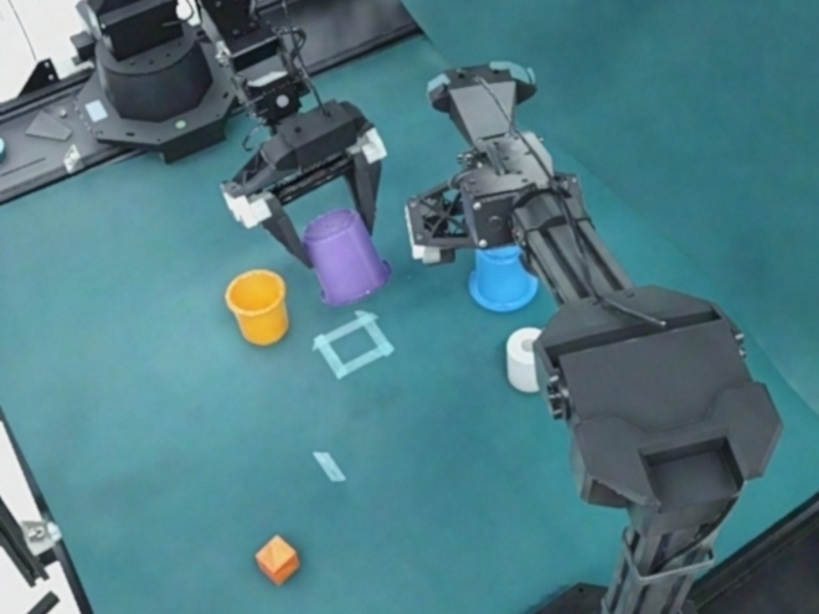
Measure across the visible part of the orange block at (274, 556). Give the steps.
Actual size ~ 3.3 cm
Edges: (264, 547), (290, 572)
Size in pixels = sqrt((290 - 264)**2 + (572 - 547)**2) = 36 px
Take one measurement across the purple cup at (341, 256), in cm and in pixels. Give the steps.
Actual size ~ 6.1 cm
Edges: (315, 270), (372, 241)
Size in pixels = sqrt((372 - 315)**2 + (270 - 241)**2) = 64 px
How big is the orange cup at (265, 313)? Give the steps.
Actual size ~ 7.7 cm
Edges: (245, 272), (278, 338)
Size in pixels = sqrt((278 - 245)**2 + (338 - 272)**2) = 74 px
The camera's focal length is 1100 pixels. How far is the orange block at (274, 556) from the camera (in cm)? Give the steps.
Distance from the camera = focal length * actual size / size in pixels = 1100 * 3.3 / 36 = 100.8 cm
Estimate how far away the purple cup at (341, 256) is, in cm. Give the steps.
Distance from the camera = focal length * actual size / size in pixels = 1100 * 6.1 / 64 = 104.8 cm
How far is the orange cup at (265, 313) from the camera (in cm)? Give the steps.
Distance from the camera = focal length * actual size / size in pixels = 1100 * 7.7 / 74 = 114.5 cm
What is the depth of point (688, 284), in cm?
120.2
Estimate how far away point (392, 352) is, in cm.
115.3
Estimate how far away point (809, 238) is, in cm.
106.3
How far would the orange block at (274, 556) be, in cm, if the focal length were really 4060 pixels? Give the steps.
Distance from the camera = focal length * actual size / size in pixels = 4060 * 3.3 / 36 = 372.2 cm
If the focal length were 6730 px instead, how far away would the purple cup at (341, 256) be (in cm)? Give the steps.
Distance from the camera = focal length * actual size / size in pixels = 6730 * 6.1 / 64 = 641.5 cm
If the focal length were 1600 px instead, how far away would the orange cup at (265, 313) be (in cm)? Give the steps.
Distance from the camera = focal length * actual size / size in pixels = 1600 * 7.7 / 74 = 166.5 cm
